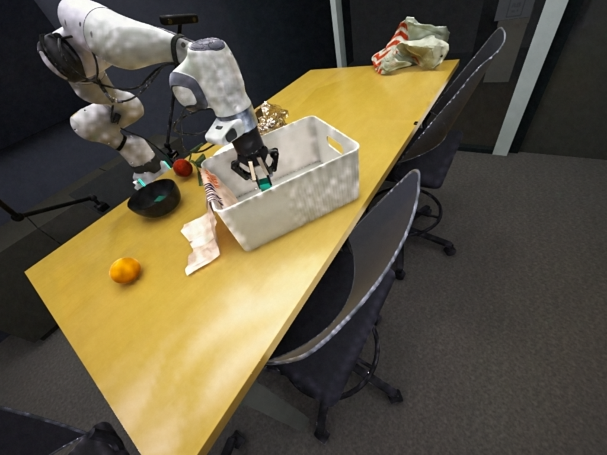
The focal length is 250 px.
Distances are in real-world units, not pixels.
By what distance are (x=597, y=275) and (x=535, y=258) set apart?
26.4cm

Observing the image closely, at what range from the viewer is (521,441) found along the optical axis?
101.0 centimetres

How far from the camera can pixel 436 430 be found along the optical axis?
42.80 inches

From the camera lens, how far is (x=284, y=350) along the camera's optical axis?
0.756 m

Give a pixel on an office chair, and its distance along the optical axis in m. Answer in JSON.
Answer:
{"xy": [323, 364], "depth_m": 0.706}

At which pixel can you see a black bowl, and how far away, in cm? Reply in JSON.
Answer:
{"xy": [146, 204], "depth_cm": 93.2}

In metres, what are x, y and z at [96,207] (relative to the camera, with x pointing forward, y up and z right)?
(1.149, 0.091, -0.948)

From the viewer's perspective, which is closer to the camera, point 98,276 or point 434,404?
point 98,276

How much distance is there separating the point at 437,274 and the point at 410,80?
111.6cm

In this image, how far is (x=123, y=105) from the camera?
92.5 centimetres

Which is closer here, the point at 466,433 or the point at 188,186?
the point at 188,186

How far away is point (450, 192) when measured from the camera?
2.023 m

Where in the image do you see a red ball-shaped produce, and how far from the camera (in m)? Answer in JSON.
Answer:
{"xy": [179, 166], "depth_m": 0.989}

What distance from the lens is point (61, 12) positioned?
56.6cm

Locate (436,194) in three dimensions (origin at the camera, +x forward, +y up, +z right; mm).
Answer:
(2044, 268, 1085)

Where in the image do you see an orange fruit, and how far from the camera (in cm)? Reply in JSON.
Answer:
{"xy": [131, 269], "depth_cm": 66.8}

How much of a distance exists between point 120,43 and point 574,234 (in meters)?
2.360

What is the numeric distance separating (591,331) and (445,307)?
0.621m

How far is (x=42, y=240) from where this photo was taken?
67.30 inches

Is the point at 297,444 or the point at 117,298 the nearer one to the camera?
the point at 117,298

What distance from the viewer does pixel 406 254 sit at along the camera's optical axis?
1.721 meters
